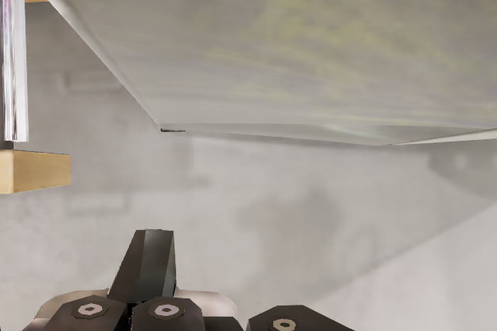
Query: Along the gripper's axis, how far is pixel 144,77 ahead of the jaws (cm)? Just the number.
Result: 30.8
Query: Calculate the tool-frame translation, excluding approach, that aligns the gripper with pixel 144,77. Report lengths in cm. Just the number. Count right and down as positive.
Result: (-3.5, -1.4)
